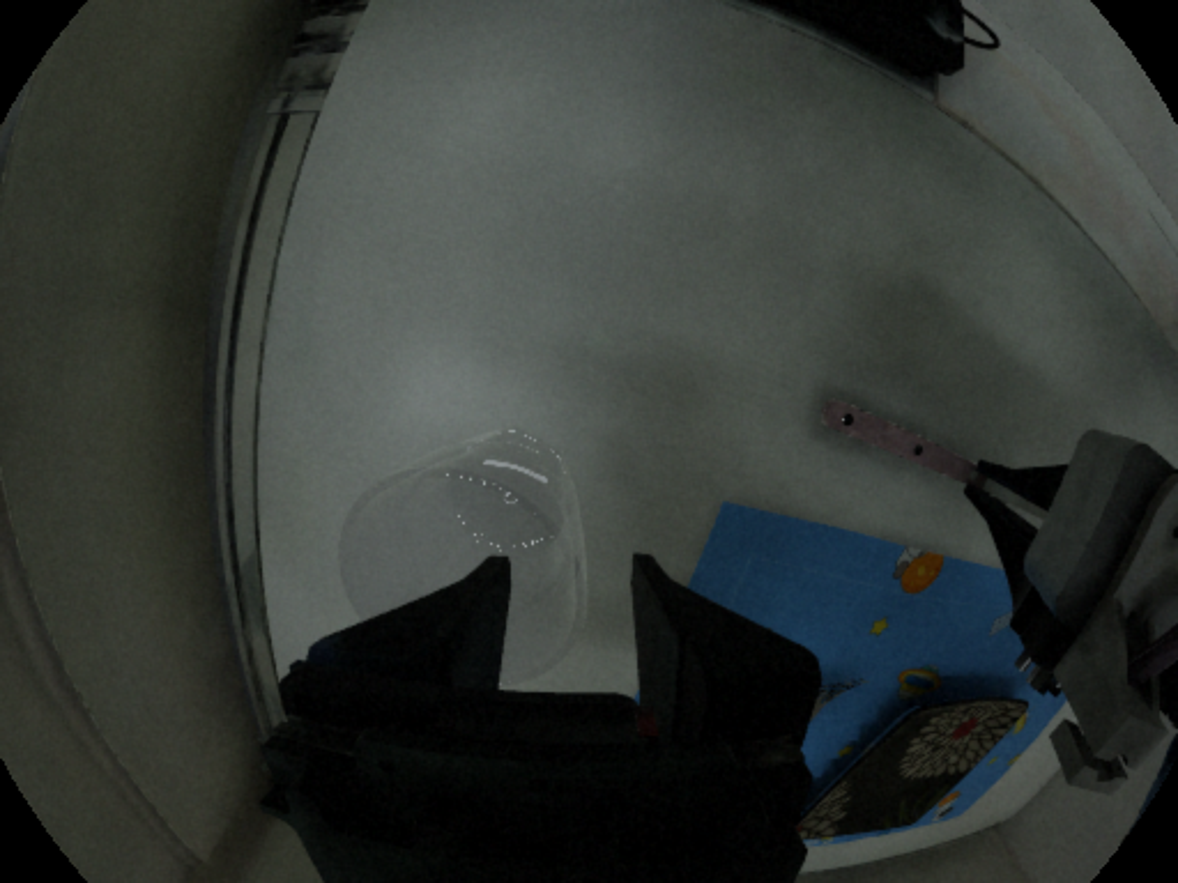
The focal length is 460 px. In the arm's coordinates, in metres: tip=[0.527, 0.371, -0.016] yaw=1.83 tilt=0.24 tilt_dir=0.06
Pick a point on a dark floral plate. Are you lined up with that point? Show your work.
Dark floral plate: pixel (932, 739)
Where the gripper would land: (573, 569)
Offset right in the picture ≈ 0.301 m
Offset up in the picture ≈ -0.231 m
Picture right, in the arm's axes = (cos(yaw), sin(yaw)) = (cos(1.83), sin(1.83)) = (-0.256, 0.967)
Picture up, in the arm's axes = (-sin(yaw), cos(yaw)) = (-0.967, -0.256)
Move = offset right × picture right + offset up × picture up = 0.301 × (-0.256, 0.967) + (-0.231) × (-0.967, -0.256) = (0.146, 0.350) m
New position = tip + move = (0.527, 0.371) + (0.146, 0.350) = (0.673, 0.721) m
Distance to move = √(0.146² + 0.350²) = 0.379 m
Lined up (within 0.02 m)? 0.379 ≥ 0.02, so no
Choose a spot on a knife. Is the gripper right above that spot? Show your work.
Knife: pixel (834, 417)
Where the gripper would land: (573, 569)
Offset right in the picture ≈ 0.111 m
Offset up in the picture ≈ 0.048 m
Picture right, in the arm's axes = (cos(yaw), sin(yaw)) = (cos(1.83), sin(1.83)) = (-0.256, 0.967)
Picture up, in the arm's axes = (-sin(yaw), cos(yaw)) = (-0.967, -0.256)
Move = offset right × picture right + offset up × picture up = 0.111 × (-0.256, 0.967) + 0.048 × (-0.967, -0.256) = (-0.075, 0.095) m
New position = tip + move = (0.527, 0.371) + (-0.075, 0.095) = (0.452, 0.466) m
Distance to move = √((-0.075)² + 0.095²) = 0.121 m
Lined up (within 0.02 m)? 0.121 ≥ 0.02, so no
